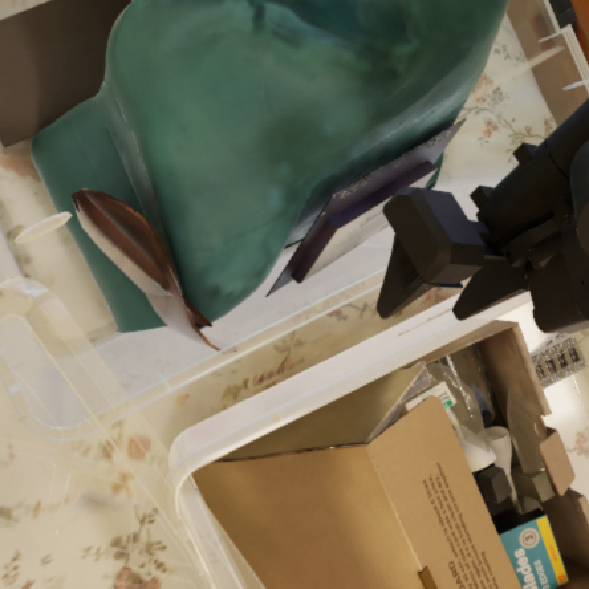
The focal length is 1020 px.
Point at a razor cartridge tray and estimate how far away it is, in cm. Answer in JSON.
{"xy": [551, 362], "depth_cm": 109.0}
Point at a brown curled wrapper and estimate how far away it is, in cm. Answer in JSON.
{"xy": [147, 254], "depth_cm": 81.5}
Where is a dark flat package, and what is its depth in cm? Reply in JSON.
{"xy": [324, 243], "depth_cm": 85.3}
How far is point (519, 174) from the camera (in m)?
0.643
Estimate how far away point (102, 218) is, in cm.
78.1
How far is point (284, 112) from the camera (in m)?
0.756
